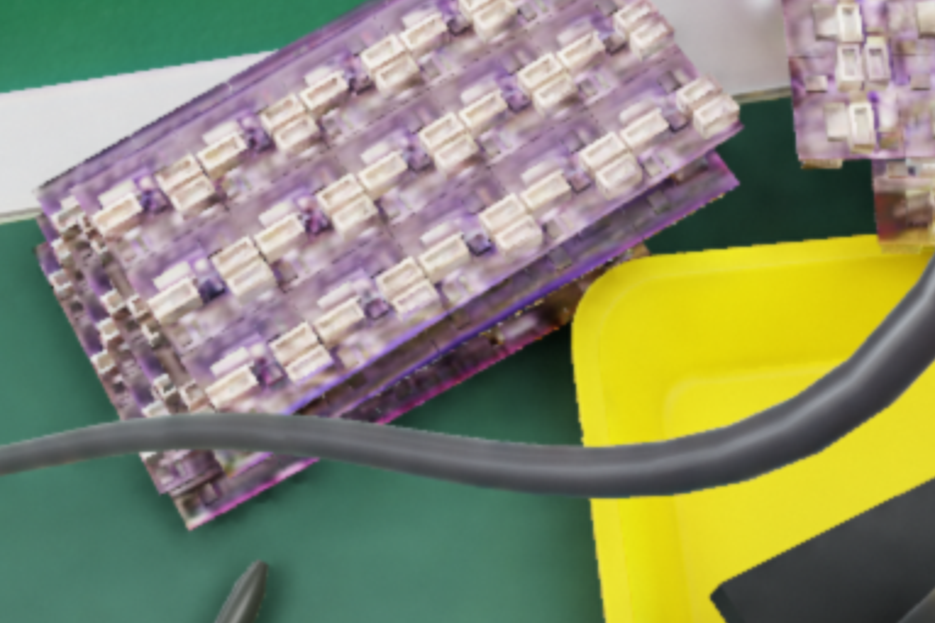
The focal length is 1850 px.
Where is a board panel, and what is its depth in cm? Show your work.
Pixel: (447, 79)
Edges: (153, 318), (654, 2)
Span in pixels = √((654 - 153)² + (318 - 2)²) = 592 px
Real span ≈ 14.4 cm
Distance = focal length × real span / span in pixels = 1850 × 14.4 / 592 = 45.0 cm
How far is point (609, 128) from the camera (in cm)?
44.9
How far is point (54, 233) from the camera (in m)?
0.481
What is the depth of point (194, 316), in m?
0.431
